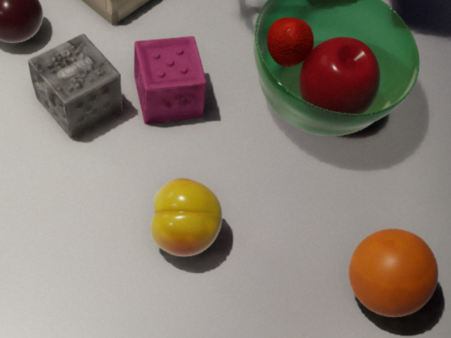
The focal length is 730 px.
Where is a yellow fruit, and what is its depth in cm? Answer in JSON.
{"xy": [195, 216], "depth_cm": 57.0}
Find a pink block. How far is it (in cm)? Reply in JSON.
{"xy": [169, 87], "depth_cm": 62.5}
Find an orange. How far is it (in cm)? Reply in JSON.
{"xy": [393, 255], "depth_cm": 57.1}
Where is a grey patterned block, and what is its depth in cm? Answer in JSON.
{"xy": [88, 75], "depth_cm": 61.7}
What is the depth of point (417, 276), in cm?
57.1
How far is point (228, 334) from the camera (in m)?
0.589
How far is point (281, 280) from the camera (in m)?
0.620
